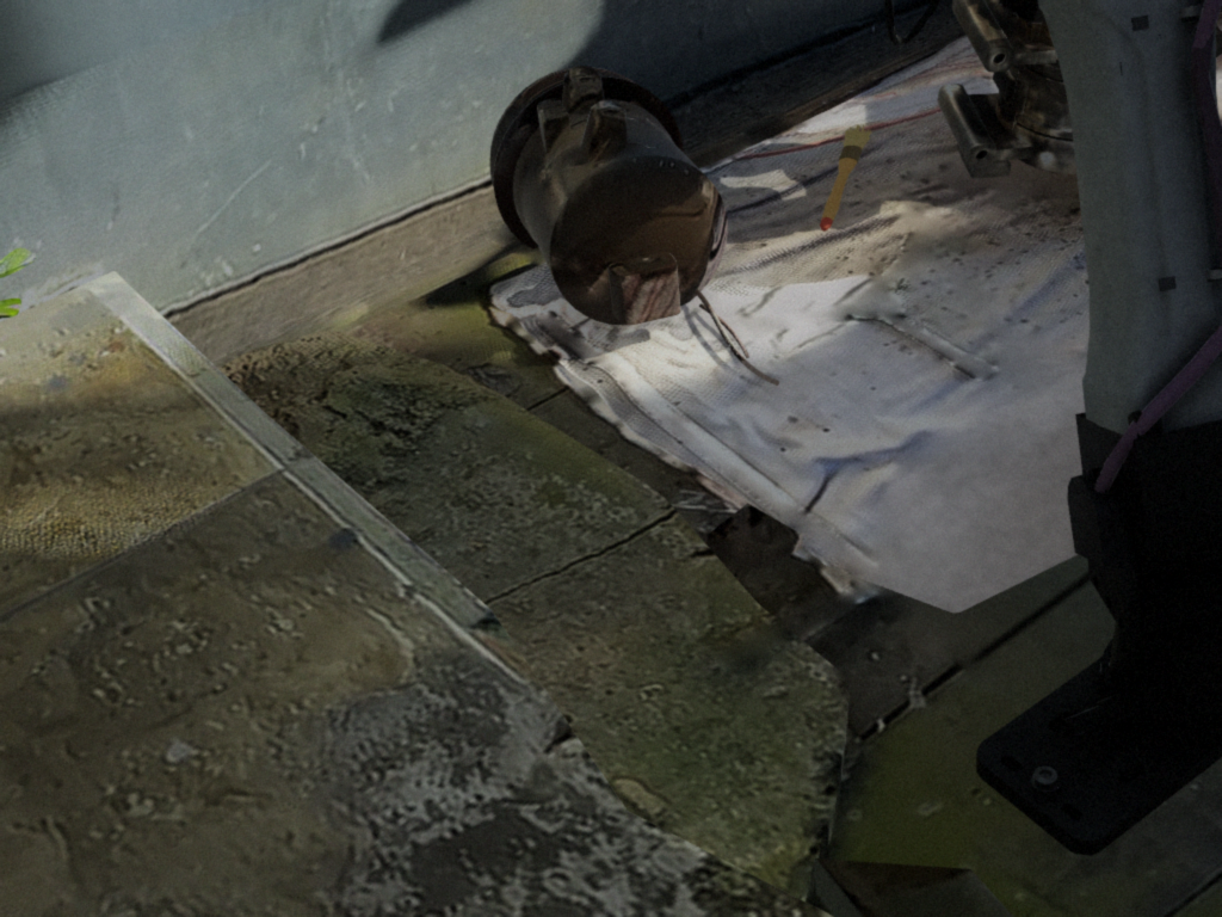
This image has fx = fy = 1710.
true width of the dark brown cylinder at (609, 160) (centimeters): 17.9
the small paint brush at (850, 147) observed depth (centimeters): 118.4
